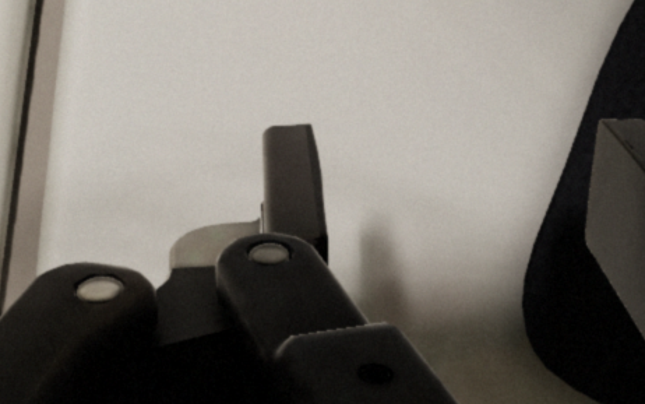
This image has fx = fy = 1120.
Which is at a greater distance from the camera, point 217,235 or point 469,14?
point 469,14
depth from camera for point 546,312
~31.7 centimeters
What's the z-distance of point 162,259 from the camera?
~32.2 centimeters
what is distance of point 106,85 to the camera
~29.6 centimeters
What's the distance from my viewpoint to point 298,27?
~29.3 centimeters
